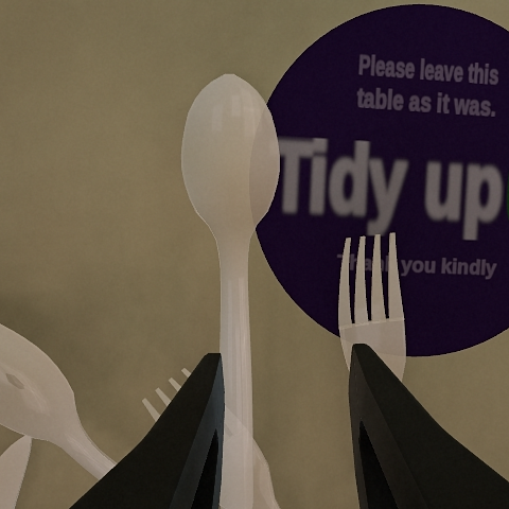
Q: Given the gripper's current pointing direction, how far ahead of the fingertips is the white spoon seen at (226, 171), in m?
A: 0.086 meters.
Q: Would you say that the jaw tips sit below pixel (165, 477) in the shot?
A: No.
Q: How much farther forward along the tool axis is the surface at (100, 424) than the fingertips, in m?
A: 0.041 meters.
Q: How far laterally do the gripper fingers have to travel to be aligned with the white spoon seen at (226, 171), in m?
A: 0.018 meters left.
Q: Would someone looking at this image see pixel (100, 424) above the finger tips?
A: No.
